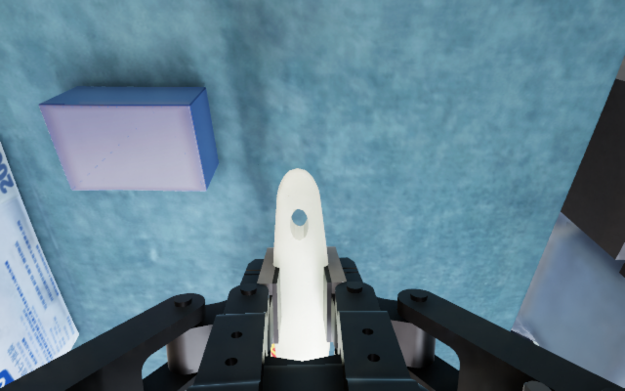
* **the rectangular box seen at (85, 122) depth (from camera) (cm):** 20.1
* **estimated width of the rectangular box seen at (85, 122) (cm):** 6.3
